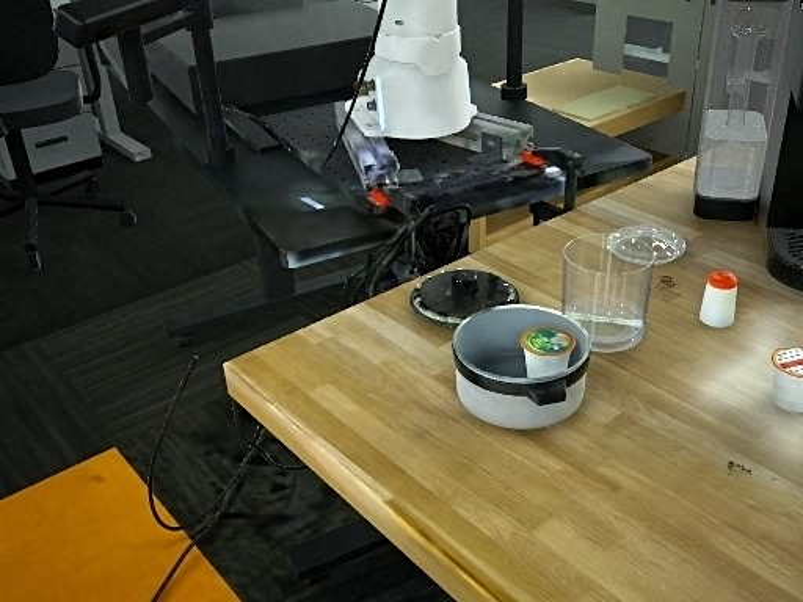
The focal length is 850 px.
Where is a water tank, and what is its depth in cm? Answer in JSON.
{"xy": [748, 58], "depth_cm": 99.8}
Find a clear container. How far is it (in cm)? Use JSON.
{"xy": [601, 267], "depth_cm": 90.5}
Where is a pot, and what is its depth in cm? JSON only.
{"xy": [501, 362], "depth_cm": 85.5}
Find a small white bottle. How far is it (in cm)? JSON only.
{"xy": [714, 311], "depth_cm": 88.7}
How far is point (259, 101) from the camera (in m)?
1.603
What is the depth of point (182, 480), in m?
1.822
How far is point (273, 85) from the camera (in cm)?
160.2
